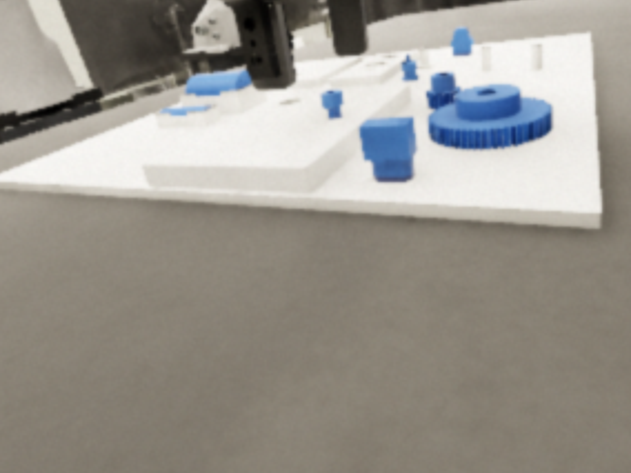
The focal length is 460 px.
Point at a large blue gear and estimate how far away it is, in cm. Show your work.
Pixel: (476, 118)
Edges: (426, 117), (553, 117)
Size in pixels = 553 − 426 = 127 px
Actual size ≈ 6.2 cm
Distance = focal length × actual size ÷ size in pixels = 460 × 6.2 ÷ 127 = 22.5 cm
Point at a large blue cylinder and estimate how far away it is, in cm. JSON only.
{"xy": [238, 78], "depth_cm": 38.5}
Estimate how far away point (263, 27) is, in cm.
20.3
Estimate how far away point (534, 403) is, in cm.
9.9
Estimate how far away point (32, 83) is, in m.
0.61
